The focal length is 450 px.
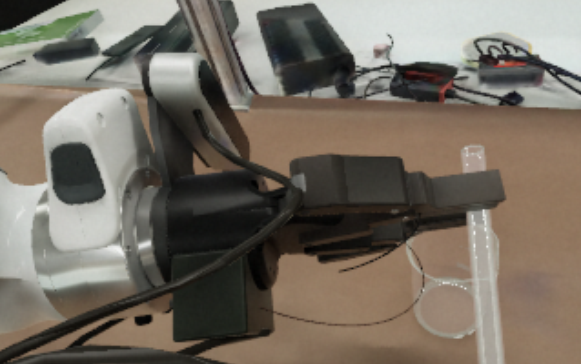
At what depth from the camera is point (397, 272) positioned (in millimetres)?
464

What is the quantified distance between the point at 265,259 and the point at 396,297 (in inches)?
9.25

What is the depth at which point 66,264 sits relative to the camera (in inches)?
9.86

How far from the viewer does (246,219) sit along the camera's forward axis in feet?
0.809

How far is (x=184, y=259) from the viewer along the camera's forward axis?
0.243m

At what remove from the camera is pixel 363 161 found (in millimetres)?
224

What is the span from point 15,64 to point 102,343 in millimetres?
852

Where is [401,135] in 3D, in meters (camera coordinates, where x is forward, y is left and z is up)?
(0.640, -0.165, 0.066)

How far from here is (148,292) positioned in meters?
0.198

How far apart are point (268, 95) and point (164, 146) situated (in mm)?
534

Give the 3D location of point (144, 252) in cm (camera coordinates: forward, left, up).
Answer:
(25.9, 7.6, -3.9)

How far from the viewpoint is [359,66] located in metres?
0.824

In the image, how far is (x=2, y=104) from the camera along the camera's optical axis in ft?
3.185
